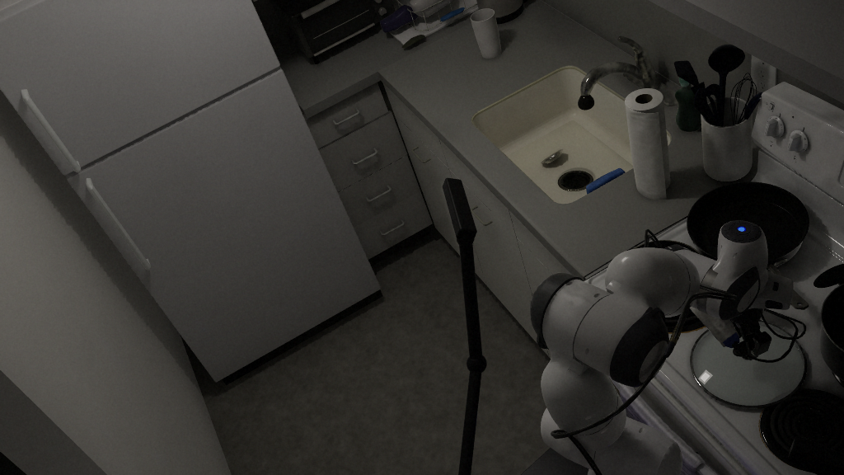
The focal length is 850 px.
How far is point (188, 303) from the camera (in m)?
3.04
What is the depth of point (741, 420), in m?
1.72
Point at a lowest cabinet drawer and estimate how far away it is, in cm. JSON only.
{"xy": [374, 238], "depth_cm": 348.2}
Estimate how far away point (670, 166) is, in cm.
228.5
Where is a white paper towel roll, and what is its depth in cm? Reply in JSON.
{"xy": [649, 157], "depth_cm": 211.2}
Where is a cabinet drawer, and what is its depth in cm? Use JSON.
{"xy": [372, 197], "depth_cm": 336.0}
